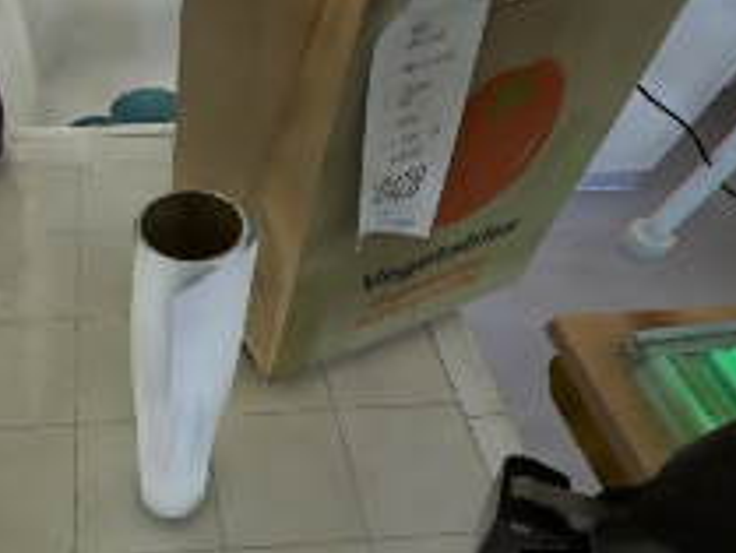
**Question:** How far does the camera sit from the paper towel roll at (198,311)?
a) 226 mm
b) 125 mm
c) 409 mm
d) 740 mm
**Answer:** a) 226 mm

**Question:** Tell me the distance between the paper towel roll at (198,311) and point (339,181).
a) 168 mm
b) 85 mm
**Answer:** a) 168 mm

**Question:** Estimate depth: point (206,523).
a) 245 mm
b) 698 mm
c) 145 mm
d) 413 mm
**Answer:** d) 413 mm

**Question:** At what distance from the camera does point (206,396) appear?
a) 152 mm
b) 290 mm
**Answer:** b) 290 mm

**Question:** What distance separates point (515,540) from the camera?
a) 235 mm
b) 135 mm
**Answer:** a) 235 mm

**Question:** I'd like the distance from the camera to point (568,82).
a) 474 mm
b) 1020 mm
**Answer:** a) 474 mm

